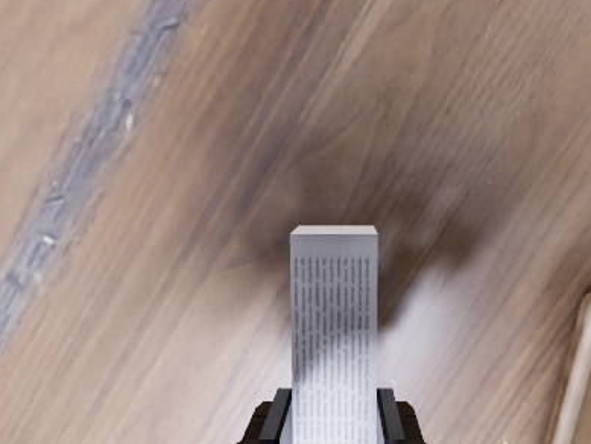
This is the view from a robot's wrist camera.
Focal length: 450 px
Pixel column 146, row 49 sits 21.0 cm from the camera.
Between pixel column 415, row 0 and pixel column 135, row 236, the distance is 16.7 cm.
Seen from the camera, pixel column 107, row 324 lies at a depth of 22.7 cm.
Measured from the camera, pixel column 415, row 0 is 19.3 cm away.
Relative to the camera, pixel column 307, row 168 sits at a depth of 20.7 cm.
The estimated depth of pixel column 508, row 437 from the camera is 21.0 cm.
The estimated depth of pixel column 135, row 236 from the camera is 22.0 cm.
